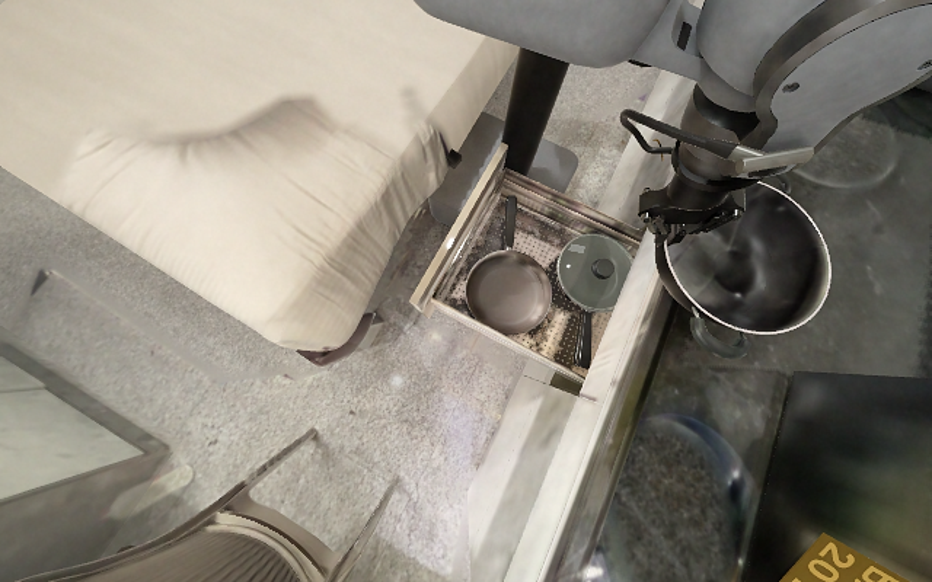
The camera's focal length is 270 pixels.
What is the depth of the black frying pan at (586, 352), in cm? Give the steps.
True span ≈ 15.2 cm
Edge pixels: (583, 367), (586, 310)
Apparent span = √((586 - 583)² + (367 - 310)²) = 57 px
Distance from the camera = focal length · true span / apparent span = 270 · 15.2 / 57 = 72.0 cm
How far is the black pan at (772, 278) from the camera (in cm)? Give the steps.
True span ≈ 22.1 cm
Edge pixels: (684, 307), (819, 230)
Apparent span = √((819 - 684)² + (307 - 230)²) = 155 px
Distance from the camera = focal length · true span / apparent span = 270 · 22.1 / 155 = 38.5 cm
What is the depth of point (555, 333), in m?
0.767
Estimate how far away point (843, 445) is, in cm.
32.8
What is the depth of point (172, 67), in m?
0.749
